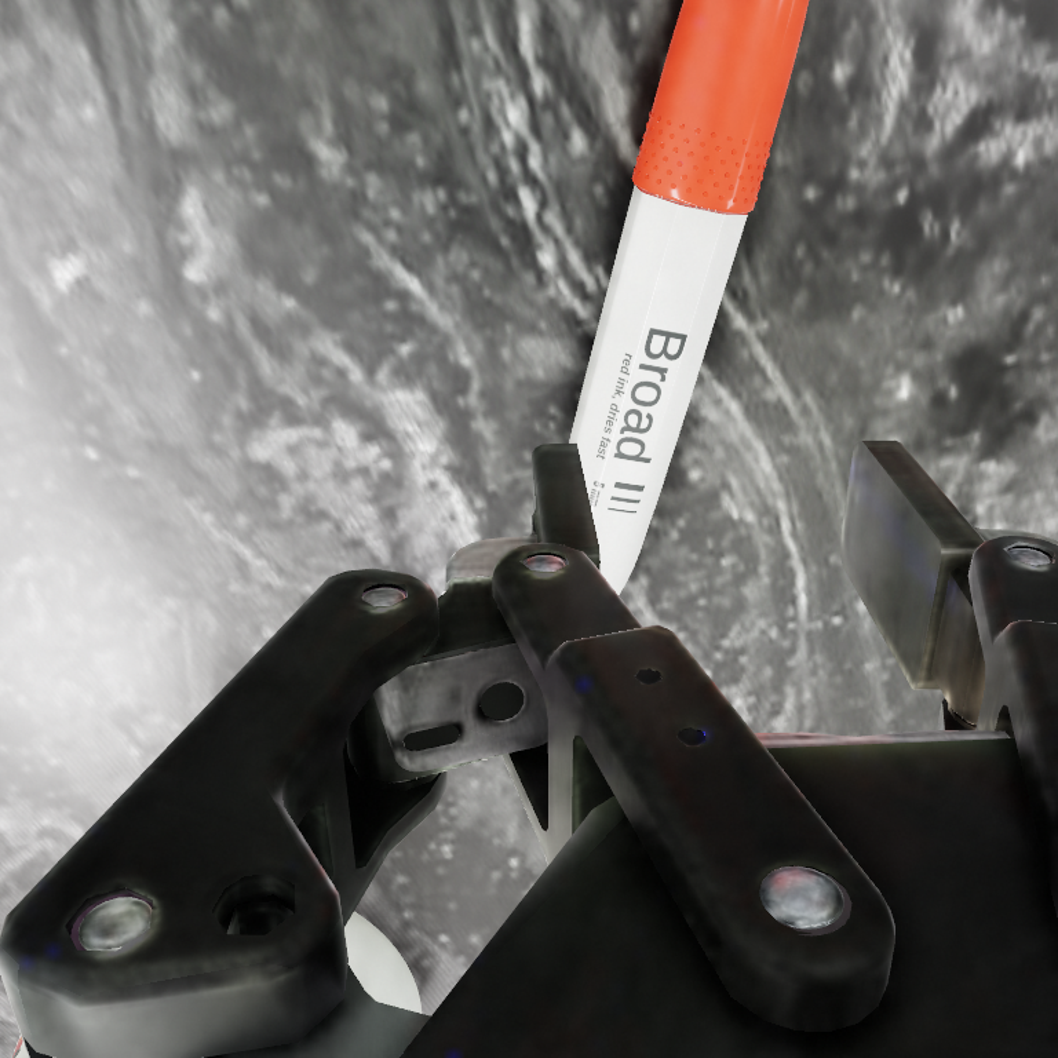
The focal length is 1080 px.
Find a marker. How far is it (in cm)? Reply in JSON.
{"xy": [635, 335], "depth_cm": 19.8}
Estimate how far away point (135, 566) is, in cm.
23.5
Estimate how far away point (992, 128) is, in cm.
19.7
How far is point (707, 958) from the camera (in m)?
0.077
